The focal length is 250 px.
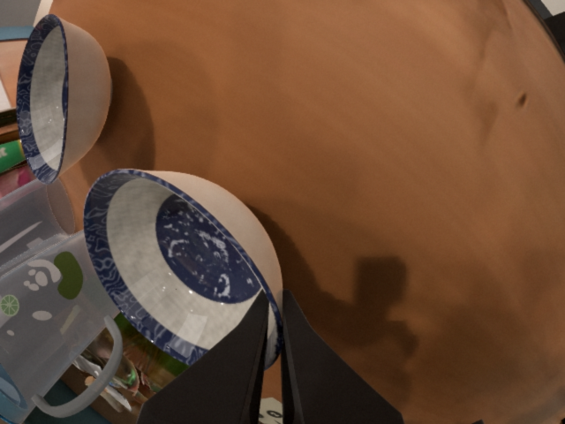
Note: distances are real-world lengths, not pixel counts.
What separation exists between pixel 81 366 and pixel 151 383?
11.3cm

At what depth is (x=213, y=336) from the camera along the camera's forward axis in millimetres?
136

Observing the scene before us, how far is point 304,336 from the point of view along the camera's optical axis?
6.5cm

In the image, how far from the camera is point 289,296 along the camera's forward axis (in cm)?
9.4

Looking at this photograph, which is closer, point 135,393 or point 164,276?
point 164,276

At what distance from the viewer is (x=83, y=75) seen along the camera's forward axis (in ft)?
0.294

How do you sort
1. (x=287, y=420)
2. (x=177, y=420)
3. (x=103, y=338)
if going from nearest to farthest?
(x=177, y=420)
(x=287, y=420)
(x=103, y=338)

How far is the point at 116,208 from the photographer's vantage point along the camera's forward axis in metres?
0.112

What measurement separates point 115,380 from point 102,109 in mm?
344

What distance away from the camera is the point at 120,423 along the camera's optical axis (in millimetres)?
244

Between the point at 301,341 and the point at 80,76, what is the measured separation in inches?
6.30

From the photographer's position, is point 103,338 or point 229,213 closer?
point 229,213

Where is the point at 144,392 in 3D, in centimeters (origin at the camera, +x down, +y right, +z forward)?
(30.3, -23.2, 29.1)

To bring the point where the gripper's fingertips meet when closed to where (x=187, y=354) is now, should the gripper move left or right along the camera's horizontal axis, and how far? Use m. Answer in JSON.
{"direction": "left", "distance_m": 0.055}

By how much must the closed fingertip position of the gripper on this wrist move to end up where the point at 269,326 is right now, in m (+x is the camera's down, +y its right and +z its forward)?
(0.016, -0.003, 0.004)

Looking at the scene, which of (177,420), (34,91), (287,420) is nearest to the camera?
(177,420)

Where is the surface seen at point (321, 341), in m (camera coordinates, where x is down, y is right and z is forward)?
(0.036, 0.011, 0.062)

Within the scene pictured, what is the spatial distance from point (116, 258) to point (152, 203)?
0.043 m

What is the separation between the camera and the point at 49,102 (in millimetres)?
130

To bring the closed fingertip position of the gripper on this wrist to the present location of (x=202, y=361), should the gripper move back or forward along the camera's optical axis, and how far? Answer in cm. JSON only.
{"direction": "back", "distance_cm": 5.7}

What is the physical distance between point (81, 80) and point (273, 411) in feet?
1.255

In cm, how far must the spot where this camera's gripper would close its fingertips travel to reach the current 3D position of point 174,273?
8.4

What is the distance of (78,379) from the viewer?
0.797 feet

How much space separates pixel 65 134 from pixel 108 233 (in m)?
0.062

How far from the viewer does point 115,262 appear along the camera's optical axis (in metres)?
0.126

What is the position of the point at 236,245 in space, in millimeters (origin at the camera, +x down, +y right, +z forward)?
(10, -14, 72)
